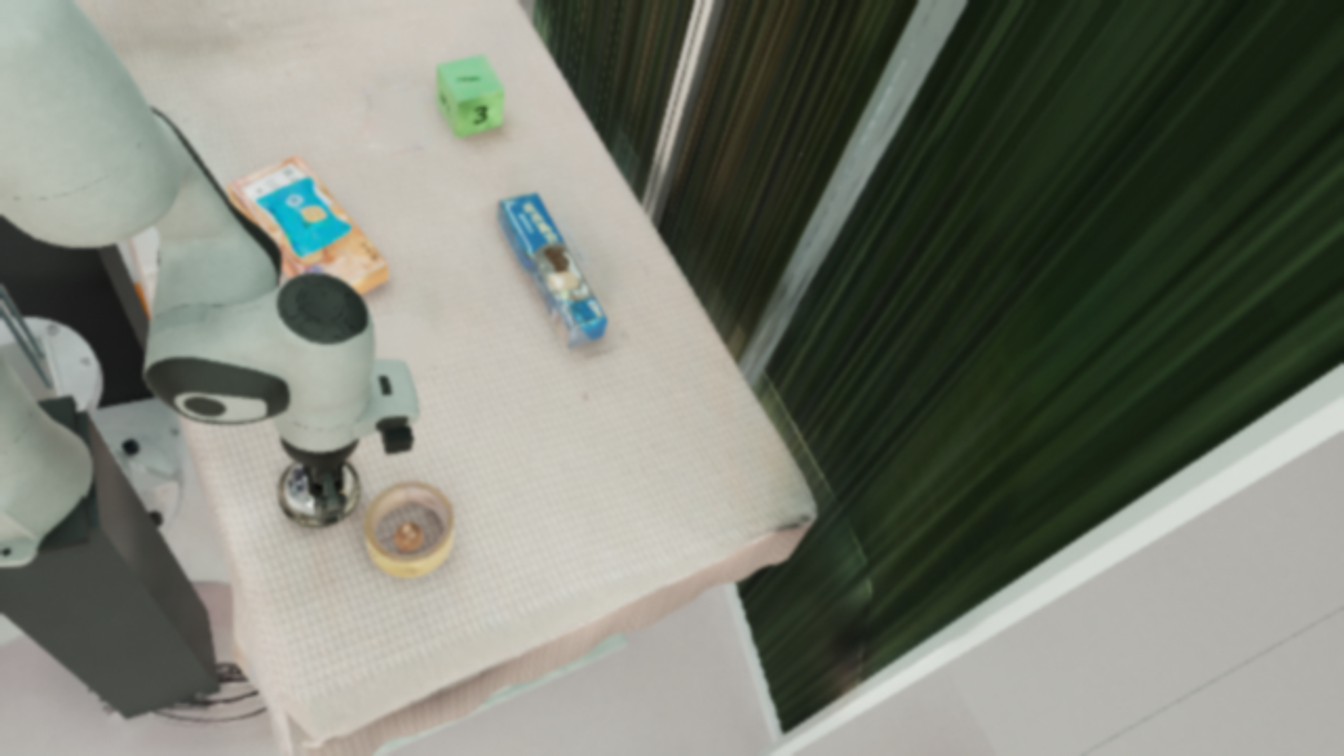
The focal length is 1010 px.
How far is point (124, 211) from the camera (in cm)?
63.0
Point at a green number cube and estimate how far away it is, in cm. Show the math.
Pixel: (465, 101)
Edges: (461, 59), (479, 132)
Apparent size = sqrt((479 - 461)**2 + (132 - 59)**2) = 75 px
Physical size ~ 9.8 cm
Depth = focal length * physical size / apparent size = 1010 * 9.8 / 75 = 132.0 cm
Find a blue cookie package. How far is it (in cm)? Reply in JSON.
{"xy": [530, 213], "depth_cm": 130.1}
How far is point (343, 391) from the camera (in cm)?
85.3
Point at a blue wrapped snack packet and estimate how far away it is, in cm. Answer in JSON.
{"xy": [316, 221], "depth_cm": 121.3}
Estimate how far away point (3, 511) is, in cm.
94.3
